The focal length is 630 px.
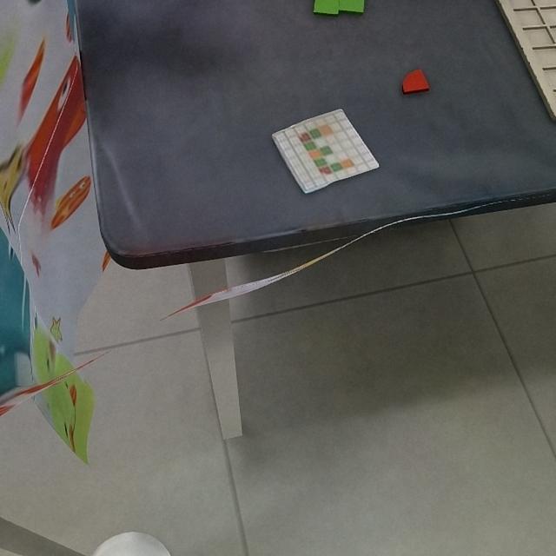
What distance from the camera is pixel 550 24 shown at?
66.6cm

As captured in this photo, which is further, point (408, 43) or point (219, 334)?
point (219, 334)

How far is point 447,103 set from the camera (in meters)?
0.617

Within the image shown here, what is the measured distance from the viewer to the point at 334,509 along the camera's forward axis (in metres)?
1.136

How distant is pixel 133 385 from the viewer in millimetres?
1242

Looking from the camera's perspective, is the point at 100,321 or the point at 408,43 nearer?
the point at 408,43

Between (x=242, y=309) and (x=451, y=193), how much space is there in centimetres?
80.9

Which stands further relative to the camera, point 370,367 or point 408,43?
point 370,367

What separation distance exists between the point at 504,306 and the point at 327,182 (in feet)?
2.975

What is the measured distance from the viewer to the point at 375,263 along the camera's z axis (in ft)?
4.560

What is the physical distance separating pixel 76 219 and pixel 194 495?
616 mm

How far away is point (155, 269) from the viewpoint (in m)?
1.370

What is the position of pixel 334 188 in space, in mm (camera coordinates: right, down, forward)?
(50, -79, 563)

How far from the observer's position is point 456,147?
590 millimetres

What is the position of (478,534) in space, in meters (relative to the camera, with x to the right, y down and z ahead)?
(0.354, 0.453, 1.121)

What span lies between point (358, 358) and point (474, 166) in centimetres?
74.9

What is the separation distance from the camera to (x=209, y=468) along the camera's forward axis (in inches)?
45.93
